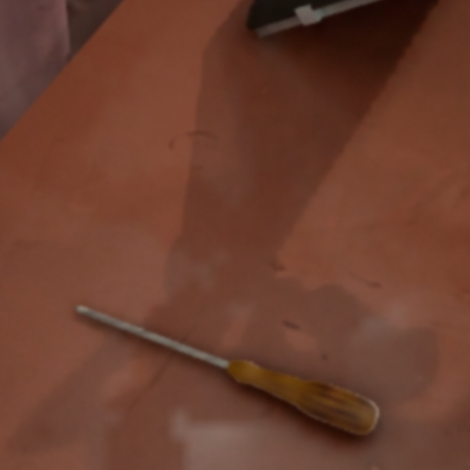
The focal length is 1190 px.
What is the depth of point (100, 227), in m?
0.85
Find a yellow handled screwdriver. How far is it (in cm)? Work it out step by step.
Position in the image: (330, 403)
Edges: (74, 308), (376, 421)
Span in the image = sqrt((376 - 74)^2 + (421 - 308)^2) = 322 px
Actual span ≈ 21.8 cm
Distance from the camera = focal length * actual span / span in the image = 1190 * 21.8 / 322 = 80.6 cm
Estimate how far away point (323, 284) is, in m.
0.83
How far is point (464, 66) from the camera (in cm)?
95.9
